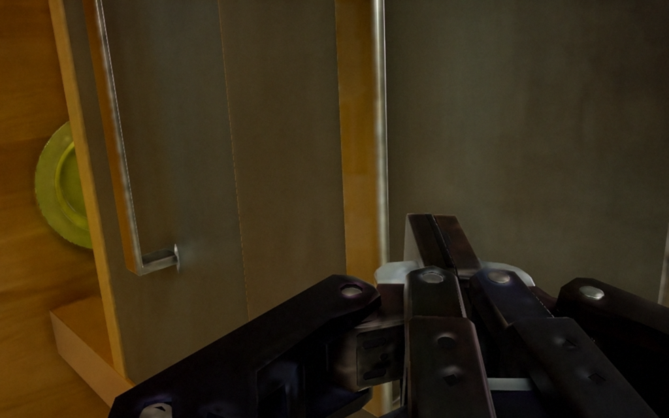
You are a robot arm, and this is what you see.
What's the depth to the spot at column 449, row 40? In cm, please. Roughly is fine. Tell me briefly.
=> Approximately 20 centimeters.
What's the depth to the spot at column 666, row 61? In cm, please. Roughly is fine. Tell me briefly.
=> Approximately 15 centimeters.
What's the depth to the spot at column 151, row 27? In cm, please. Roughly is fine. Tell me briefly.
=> Approximately 35 centimeters.
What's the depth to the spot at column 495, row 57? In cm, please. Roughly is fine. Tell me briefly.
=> Approximately 19 centimeters.
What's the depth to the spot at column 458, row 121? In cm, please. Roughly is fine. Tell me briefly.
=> Approximately 20 centimeters.
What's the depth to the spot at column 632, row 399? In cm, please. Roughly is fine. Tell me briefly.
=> Approximately 8 centimeters.
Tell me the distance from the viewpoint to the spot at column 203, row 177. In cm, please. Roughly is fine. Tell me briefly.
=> The depth is 35 centimeters.
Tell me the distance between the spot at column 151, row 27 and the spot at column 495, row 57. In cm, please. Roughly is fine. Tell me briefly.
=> 25 centimeters
